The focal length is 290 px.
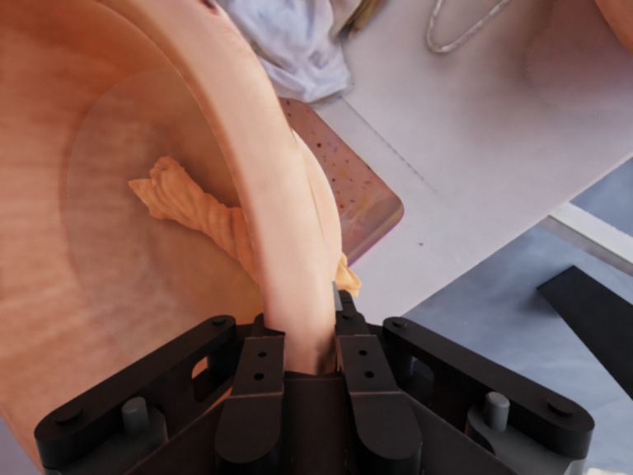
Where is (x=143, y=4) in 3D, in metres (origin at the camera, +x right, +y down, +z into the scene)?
(-0.061, -0.082, 0.101)

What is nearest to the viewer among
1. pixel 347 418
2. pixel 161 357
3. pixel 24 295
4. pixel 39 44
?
pixel 347 418

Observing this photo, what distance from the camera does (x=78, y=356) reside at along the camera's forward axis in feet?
0.842

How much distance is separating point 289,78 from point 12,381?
1.180 feet

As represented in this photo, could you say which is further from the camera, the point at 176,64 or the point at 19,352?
the point at 19,352

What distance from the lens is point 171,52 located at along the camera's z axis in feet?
0.328

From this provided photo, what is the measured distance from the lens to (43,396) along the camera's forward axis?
8.97 inches

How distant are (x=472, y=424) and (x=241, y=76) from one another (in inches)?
4.70

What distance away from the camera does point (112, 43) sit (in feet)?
0.543

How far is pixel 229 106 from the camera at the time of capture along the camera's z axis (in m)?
0.095

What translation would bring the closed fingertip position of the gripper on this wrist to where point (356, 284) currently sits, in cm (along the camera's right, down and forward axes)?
(3.1, 0.1, 6.7)

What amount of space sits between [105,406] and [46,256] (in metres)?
0.274

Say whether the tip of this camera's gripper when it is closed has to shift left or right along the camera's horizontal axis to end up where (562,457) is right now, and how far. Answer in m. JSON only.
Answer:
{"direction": "right", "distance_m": 0.056}

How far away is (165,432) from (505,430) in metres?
0.086

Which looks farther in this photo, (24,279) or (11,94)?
(24,279)

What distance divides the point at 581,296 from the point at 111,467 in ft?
3.826

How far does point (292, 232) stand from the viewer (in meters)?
0.094

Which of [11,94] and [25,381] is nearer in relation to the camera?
[11,94]

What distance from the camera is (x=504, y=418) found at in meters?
0.070

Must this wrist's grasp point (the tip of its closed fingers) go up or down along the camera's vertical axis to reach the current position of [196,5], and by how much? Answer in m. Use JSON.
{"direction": "up", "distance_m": 0.111}

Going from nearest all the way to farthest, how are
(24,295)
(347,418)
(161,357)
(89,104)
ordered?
(347,418) → (161,357) → (89,104) → (24,295)

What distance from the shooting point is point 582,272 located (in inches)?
37.32

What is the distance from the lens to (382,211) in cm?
44.1

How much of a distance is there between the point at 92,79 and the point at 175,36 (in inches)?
6.26

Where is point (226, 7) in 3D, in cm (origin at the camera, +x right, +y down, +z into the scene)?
(-8.5, -21.7, 27.3)

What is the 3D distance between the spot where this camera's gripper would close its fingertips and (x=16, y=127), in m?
0.254

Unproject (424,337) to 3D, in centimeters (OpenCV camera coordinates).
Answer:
(3.6, 3.4, 9.8)
